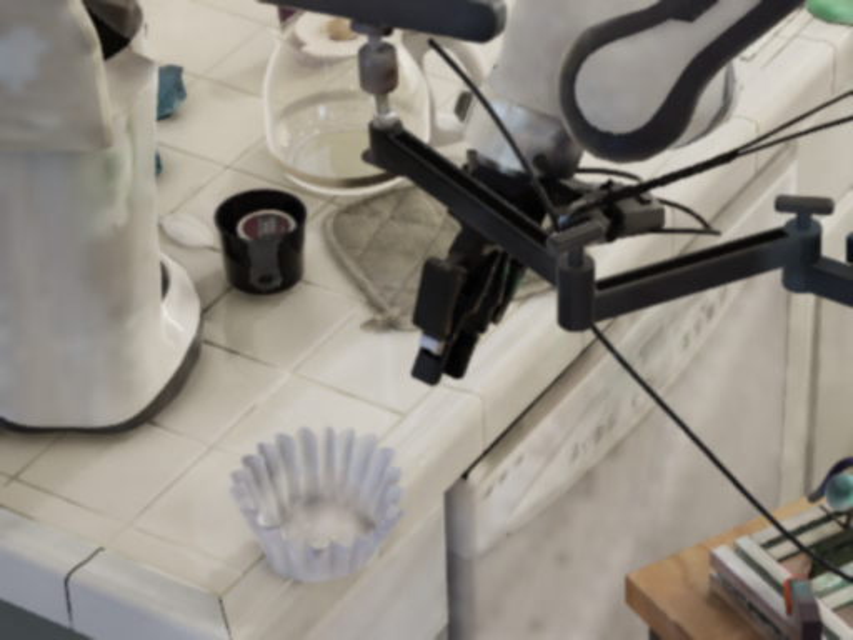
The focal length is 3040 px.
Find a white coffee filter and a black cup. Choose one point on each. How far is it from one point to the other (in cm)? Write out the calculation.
White coffee filter: at (305, 485), depth ≈ 232.2 cm
Black cup: at (274, 270), depth ≈ 249.0 cm
Difference across the image ≈ 17.0 cm
Depth difference = 249.0 − 232.2 = 16.8 cm
Total distance = √(difference across the image² + depth difference²) = √(17.0² + 16.8²) = 23.9 cm
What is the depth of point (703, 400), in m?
2.83
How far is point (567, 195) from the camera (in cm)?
220.8
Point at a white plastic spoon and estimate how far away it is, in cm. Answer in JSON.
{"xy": [182, 234], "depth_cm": 262.5}
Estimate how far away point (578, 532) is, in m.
2.68
